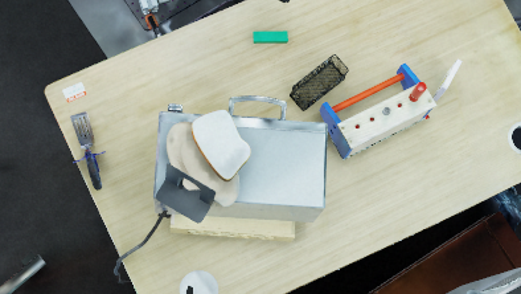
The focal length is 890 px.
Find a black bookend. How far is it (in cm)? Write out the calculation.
Location: (192, 203)
Edges: (164, 182), (210, 209)
Span in the image = √((210 - 164)² + (209 - 182)²) = 53 px
Real span ≈ 11.7 cm
Distance from the camera = focal length · real span / span in the image = 890 · 11.7 / 53 = 196.5 cm
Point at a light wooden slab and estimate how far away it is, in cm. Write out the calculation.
Location: (237, 232)
Edges: (170, 222), (294, 232)
Span in the image = √((294 - 170)² + (232 - 222)²) = 124 px
Real span ≈ 29.9 cm
Distance from the camera = focal length · real span / span in the image = 890 · 29.9 / 124 = 214.6 cm
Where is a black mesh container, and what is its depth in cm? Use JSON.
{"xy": [294, 98], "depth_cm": 228.1}
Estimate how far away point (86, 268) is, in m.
3.083
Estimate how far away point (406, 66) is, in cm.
224.7
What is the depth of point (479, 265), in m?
3.061
